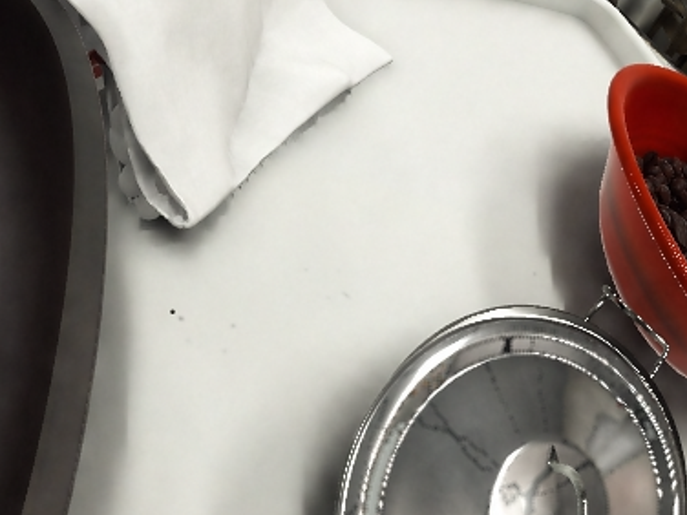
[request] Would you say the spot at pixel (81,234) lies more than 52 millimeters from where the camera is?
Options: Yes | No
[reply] Yes
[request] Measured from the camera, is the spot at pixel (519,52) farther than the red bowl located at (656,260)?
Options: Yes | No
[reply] Yes
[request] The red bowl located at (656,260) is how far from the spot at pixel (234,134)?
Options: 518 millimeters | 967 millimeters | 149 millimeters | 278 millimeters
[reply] 149 millimeters
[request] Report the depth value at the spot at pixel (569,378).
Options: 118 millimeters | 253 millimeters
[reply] 118 millimeters
